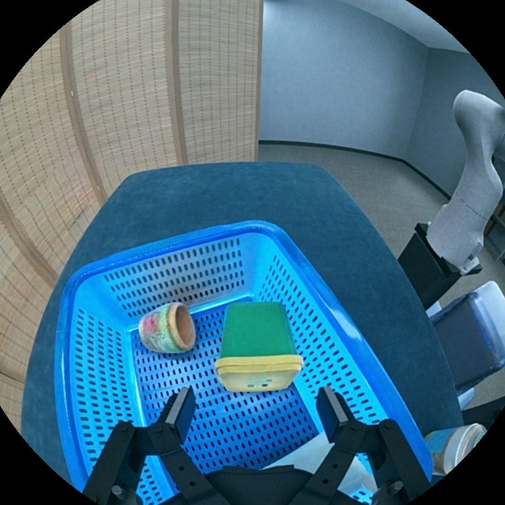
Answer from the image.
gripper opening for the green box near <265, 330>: 60 mm
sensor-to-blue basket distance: 179 mm
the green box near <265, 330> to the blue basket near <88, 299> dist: 203 mm
